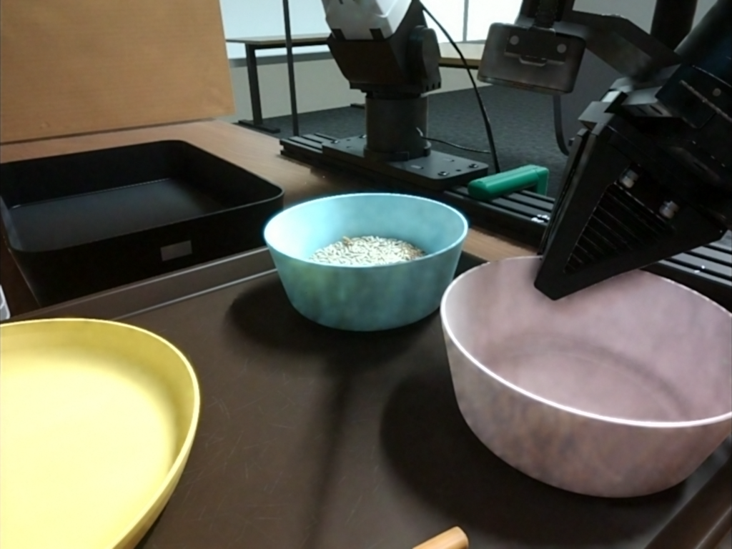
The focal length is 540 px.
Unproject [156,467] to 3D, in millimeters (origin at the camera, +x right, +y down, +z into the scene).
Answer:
(-82, 76, 214)

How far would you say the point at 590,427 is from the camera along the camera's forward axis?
0.554 feet

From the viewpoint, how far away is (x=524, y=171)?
1.595 feet

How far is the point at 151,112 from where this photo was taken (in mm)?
892

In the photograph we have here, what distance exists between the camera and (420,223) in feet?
1.20

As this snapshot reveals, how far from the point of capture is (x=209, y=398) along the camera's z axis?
257 millimetres

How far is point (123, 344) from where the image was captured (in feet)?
0.90

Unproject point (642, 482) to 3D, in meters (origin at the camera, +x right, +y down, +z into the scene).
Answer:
(0.094, 0.071, 0.185)

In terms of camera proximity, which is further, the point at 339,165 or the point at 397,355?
the point at 339,165

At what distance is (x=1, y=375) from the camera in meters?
0.27

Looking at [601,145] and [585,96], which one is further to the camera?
[585,96]

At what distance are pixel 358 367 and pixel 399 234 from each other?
0.13 metres

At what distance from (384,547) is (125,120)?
0.87 meters

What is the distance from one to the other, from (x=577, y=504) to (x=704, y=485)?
0.167 ft

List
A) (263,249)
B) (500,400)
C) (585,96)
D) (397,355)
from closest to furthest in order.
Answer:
1. (500,400)
2. (397,355)
3. (263,249)
4. (585,96)

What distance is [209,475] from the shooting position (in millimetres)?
214

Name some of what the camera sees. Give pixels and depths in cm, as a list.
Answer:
- light blue bowl (394, 292): 28.3 cm

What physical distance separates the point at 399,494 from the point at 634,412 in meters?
0.11
